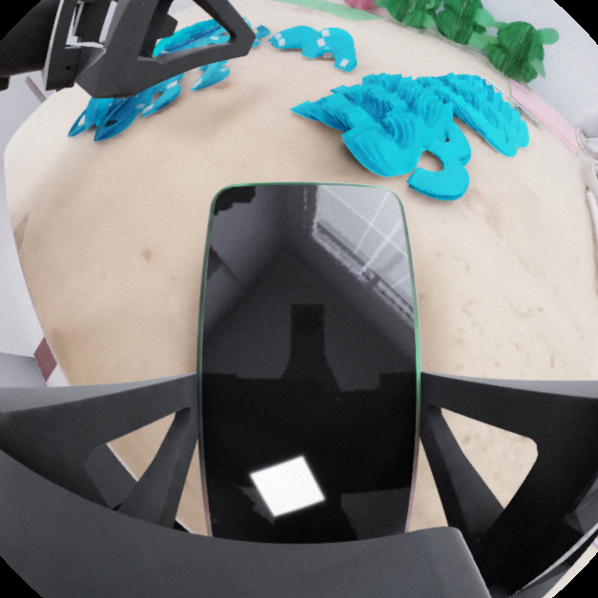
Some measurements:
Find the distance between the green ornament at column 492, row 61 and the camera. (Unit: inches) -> 7.7 inches
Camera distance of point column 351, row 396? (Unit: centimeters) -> 8.4 centimeters
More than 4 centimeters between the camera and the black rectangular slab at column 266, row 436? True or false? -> true
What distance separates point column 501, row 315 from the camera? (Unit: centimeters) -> 12.6 centimeters
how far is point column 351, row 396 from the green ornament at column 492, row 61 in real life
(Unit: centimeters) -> 44.6 centimeters
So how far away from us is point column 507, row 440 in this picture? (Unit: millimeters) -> 107 millimeters
